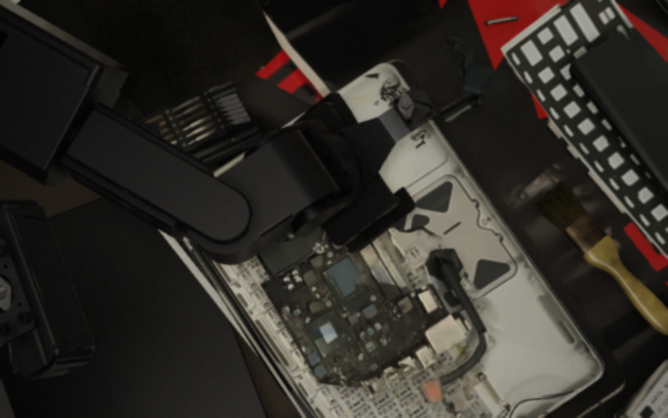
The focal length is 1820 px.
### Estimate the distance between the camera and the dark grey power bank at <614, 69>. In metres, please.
approximately 1.59 m

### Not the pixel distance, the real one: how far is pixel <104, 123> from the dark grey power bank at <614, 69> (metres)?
approximately 0.47 m

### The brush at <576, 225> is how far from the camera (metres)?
approximately 1.57 m

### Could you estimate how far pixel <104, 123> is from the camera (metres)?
approximately 1.37 m

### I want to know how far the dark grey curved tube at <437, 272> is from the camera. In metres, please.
approximately 1.56 m

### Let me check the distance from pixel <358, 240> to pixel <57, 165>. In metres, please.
approximately 0.26 m

